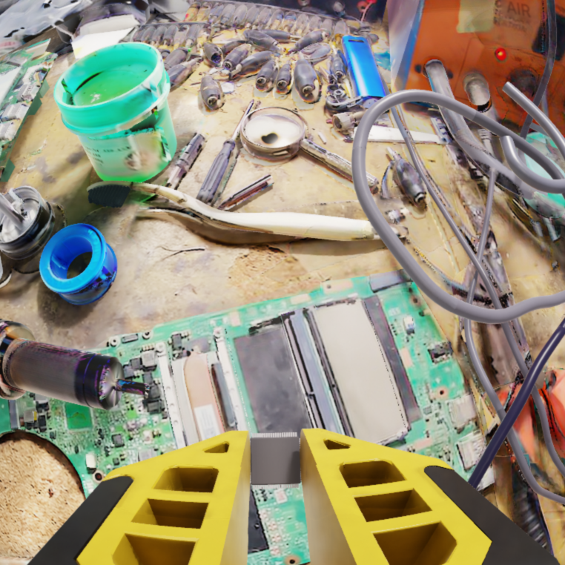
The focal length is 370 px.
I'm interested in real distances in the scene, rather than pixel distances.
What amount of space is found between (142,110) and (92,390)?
13.4 centimetres

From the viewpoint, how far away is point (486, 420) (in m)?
0.161

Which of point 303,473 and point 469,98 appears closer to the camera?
point 303,473

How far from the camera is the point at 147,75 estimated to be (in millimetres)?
178

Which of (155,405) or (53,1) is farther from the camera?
(53,1)

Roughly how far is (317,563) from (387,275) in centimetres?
14.2

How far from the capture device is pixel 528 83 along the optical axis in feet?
0.654

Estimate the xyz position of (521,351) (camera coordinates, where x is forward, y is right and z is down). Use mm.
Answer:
(166, 126, 37)

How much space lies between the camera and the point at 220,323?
17.4cm

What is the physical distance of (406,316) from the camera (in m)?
0.178

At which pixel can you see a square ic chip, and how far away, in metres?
[274, 456], 0.092 metres

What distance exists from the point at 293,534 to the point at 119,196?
0.654 feet

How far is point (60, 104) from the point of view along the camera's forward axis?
148mm

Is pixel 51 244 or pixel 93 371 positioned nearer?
pixel 93 371

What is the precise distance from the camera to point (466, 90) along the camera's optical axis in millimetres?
217

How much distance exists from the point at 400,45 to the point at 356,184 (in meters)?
0.182

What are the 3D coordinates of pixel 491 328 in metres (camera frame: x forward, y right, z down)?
(0.170, 0.108, 0.024)

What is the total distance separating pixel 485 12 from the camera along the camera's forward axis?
16.4 centimetres

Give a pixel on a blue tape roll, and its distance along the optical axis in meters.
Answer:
(81, 294), 0.170 meters
